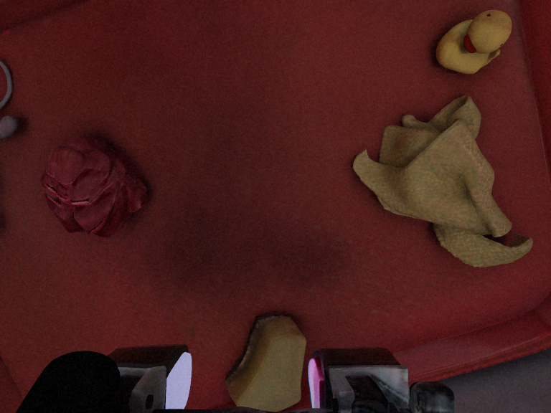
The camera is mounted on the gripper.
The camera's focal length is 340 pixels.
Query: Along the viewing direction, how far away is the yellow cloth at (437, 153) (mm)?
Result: around 168 mm
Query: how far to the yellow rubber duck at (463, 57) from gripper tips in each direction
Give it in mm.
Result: right 109 mm; up 149 mm; forward 28 mm
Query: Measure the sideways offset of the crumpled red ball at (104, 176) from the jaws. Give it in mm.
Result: left 80 mm
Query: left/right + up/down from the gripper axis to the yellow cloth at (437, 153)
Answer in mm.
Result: right 91 mm; up 96 mm
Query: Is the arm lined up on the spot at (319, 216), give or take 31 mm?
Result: no
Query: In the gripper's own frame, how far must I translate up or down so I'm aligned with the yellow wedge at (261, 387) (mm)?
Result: down 38 mm
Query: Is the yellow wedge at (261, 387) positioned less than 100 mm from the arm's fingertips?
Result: yes
